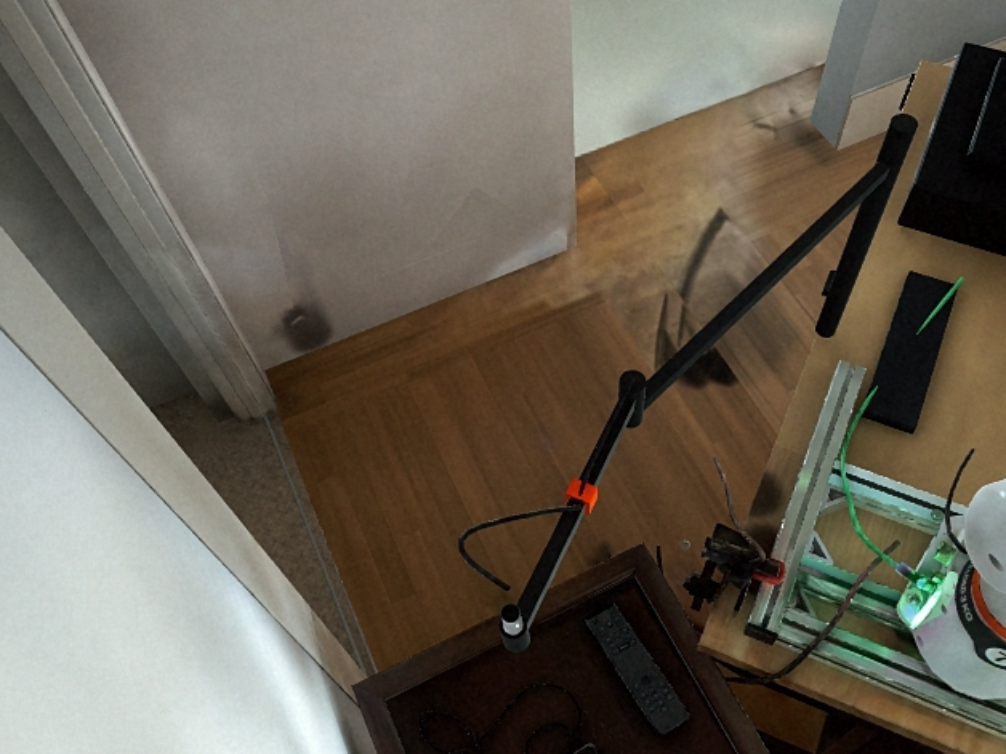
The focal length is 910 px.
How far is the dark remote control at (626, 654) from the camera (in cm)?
114.9
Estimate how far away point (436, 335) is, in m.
2.269
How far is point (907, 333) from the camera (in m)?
1.328
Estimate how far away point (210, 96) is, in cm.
160.3
